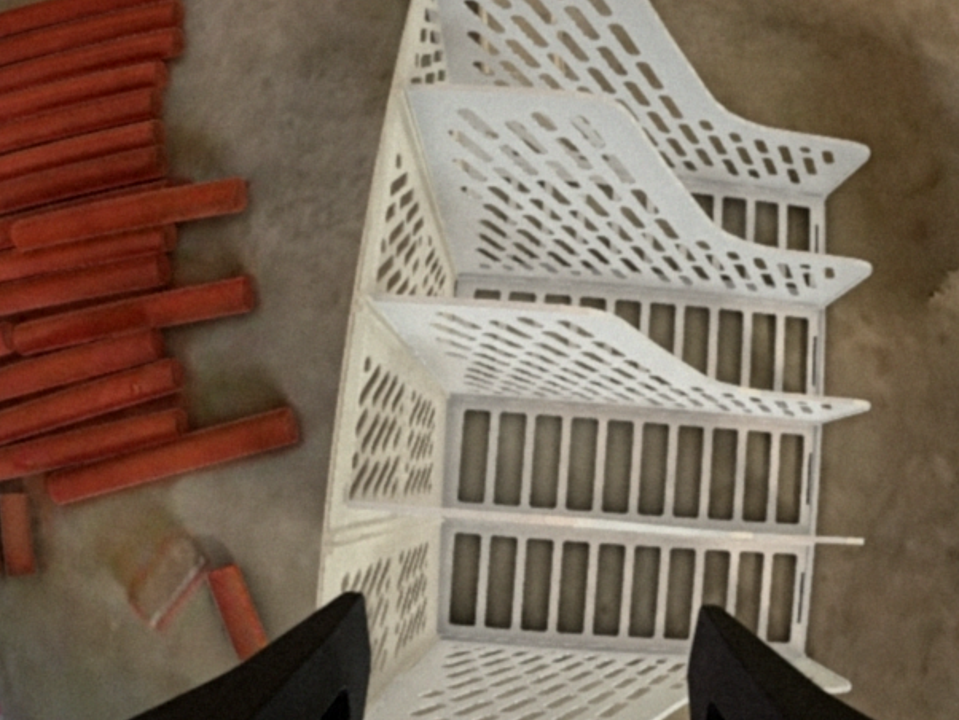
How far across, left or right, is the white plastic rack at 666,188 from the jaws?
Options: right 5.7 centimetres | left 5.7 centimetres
right 5.7 centimetres
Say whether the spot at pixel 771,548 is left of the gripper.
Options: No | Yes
No
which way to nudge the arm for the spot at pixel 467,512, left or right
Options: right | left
left
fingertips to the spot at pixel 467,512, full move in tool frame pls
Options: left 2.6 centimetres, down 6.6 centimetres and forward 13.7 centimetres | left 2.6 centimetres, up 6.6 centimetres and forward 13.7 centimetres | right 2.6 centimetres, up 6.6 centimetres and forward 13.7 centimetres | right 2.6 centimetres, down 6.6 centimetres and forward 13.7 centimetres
left 2.6 centimetres, down 6.6 centimetres and forward 13.7 centimetres
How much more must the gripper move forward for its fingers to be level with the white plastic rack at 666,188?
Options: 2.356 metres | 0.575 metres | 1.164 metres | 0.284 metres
0.284 metres
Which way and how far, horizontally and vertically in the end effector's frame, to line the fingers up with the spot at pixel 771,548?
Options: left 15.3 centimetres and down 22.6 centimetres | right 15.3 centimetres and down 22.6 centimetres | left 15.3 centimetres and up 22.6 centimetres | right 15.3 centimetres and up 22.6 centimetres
right 15.3 centimetres and down 22.6 centimetres
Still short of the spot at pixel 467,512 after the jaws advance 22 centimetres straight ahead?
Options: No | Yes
No
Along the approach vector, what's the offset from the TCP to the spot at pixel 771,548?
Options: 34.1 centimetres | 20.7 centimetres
34.1 centimetres
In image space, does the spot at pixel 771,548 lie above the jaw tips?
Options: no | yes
yes
